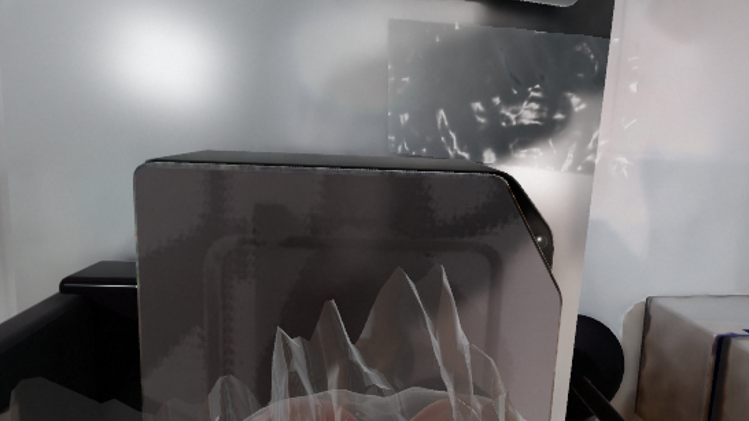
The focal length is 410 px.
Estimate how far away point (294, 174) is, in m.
0.269
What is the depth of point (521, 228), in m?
0.283
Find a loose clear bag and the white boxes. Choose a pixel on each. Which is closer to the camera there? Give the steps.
Loose clear bag: pixel (560, 128), depth ≈ 42.2 cm
White boxes: pixel (687, 335), depth ≈ 115.9 cm
Depths: 42.2 < 115.9
Answer: loose clear bag
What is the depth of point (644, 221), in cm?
129.5
